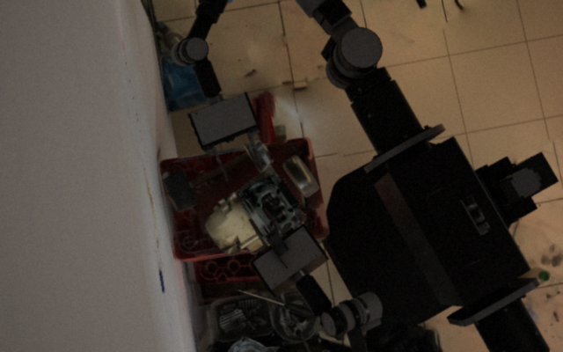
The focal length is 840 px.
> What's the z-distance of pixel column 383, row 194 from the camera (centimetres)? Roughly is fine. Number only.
200
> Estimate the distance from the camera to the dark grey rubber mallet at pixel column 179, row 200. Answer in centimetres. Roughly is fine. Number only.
215
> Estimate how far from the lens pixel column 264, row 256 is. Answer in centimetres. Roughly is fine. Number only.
178
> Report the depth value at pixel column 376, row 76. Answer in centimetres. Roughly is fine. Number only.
190
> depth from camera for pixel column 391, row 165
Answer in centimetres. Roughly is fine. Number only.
191
